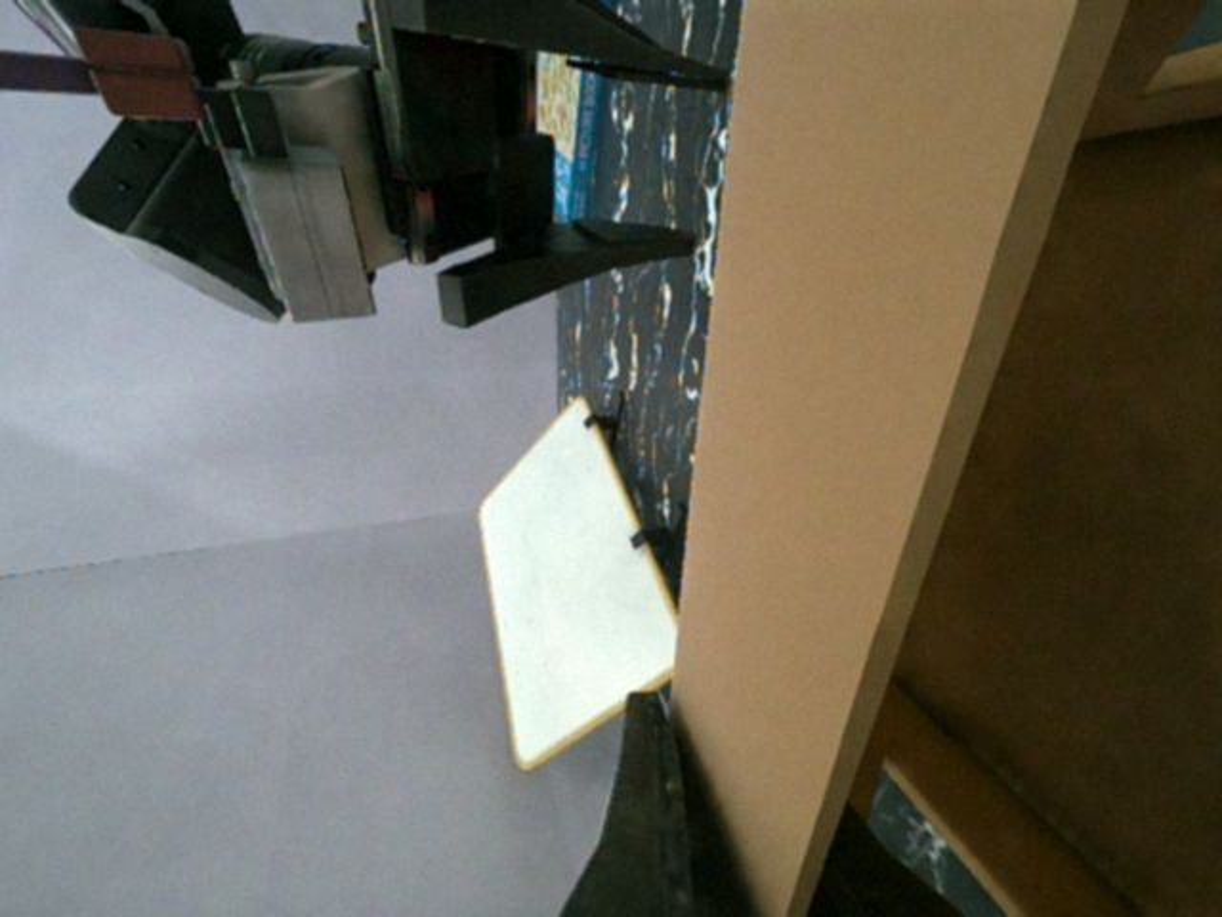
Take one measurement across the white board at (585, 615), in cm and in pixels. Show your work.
Actual size ≈ 30.0 cm
Endpoints: (556, 418), (602, 723)
Size in the image = sqrt((602 - 556)^2 + (723 - 418)^2) = 308 px
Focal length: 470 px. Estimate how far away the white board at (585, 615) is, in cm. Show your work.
Depth = focal length * actual size / size in the image = 470 * 30.0 / 308 = 45.8 cm
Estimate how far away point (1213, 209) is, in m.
0.106
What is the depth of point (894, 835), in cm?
21.5
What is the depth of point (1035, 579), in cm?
14.7
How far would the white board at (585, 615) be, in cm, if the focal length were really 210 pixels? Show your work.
Depth = focal length * actual size / size in the image = 210 * 30.0 / 308 = 20.5 cm
